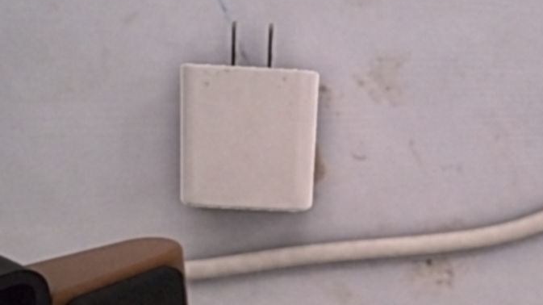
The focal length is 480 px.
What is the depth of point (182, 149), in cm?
16.6
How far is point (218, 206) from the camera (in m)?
0.168
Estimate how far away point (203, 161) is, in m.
0.164
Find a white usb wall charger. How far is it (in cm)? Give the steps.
Location: (227, 167)
Opposite edges: (180, 112), (316, 119)
Size in the image = sqrt((316 - 180)**2 + (119 - 112)**2) = 136 px
Physical size ~ 4.6 cm
Distance from the camera = focal length * physical size / size in the image = 480 * 4.6 / 136 = 16.2 cm
